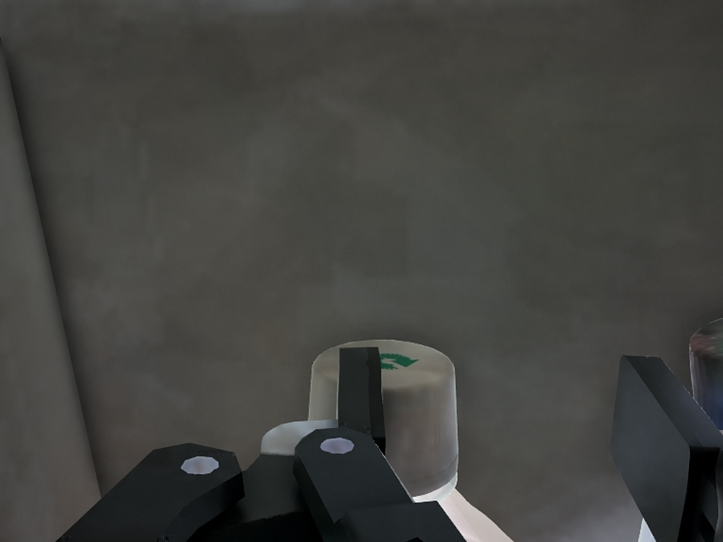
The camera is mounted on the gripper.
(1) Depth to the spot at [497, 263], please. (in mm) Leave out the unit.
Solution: 217
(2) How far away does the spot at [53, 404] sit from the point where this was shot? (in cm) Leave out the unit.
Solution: 20.9
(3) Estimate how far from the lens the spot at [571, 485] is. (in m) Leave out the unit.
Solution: 0.234
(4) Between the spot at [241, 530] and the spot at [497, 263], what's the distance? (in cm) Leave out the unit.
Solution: 12.1
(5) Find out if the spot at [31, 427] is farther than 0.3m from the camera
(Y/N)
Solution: N
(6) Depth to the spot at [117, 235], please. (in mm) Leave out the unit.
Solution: 215
